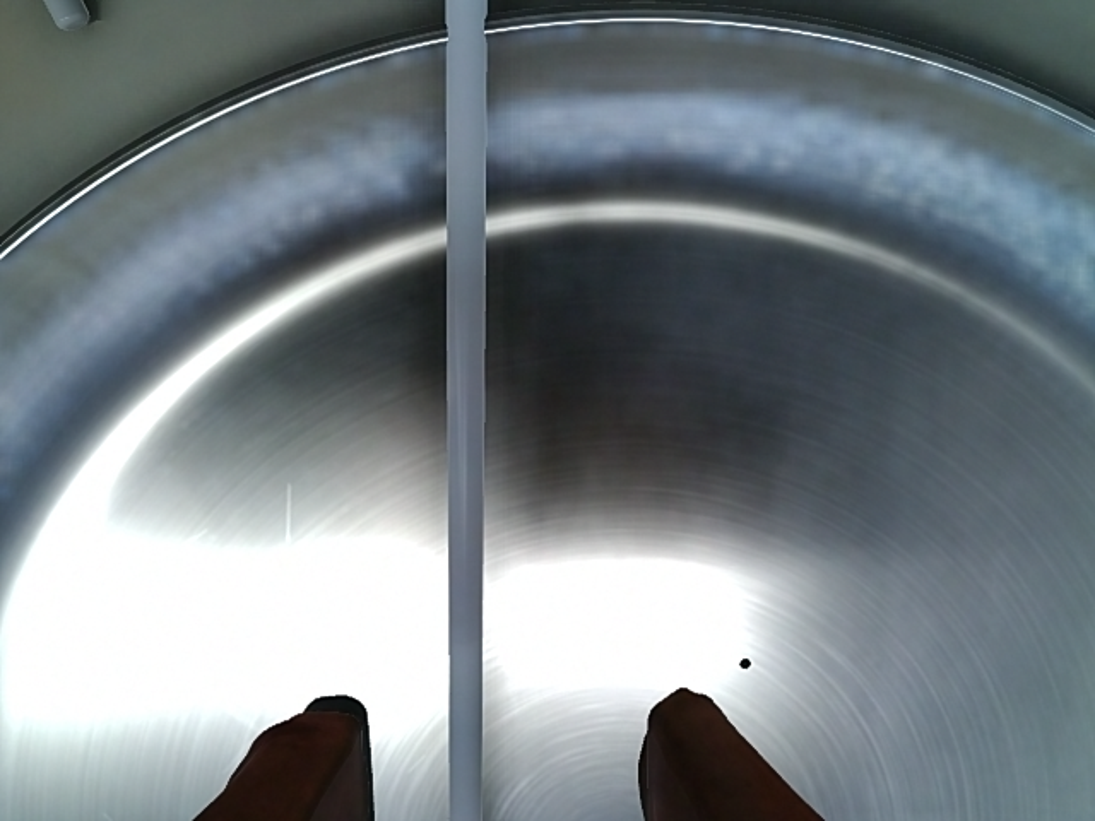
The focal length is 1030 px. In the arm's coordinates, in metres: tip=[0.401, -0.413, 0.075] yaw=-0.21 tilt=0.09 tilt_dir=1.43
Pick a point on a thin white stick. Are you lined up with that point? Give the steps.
Thin white stick: pixel (466, 750)
Going straight down, the gripper lands at: (513, 613)
Offset right in the picture ~ -0.007 m
Offset up in the picture ~ -0.016 m
Picture right, in the arm's axes = (cos(yaw), sin(yaw)) = (cos(-0.21), sin(-0.21)) = (0.978, -0.208)
Picture up, in the arm's axes = (-sin(yaw), cos(yaw)) = (0.208, 0.978)
Move = offset right * picture right + offset up * picture up = -0.007 * (0.978, -0.208) + (-0.016) * (0.208, 0.978) = (-0.010, -0.014) m
New position = tip + move = (0.401, -0.413) + (-0.010, -0.014) = (0.391, -0.427) m
Distance to move = sqrt((-0.010)**2 + (-0.014)**2) = 0.017 m
Lined up (within 0.02 m)? 0.017 < 0.02, so yes
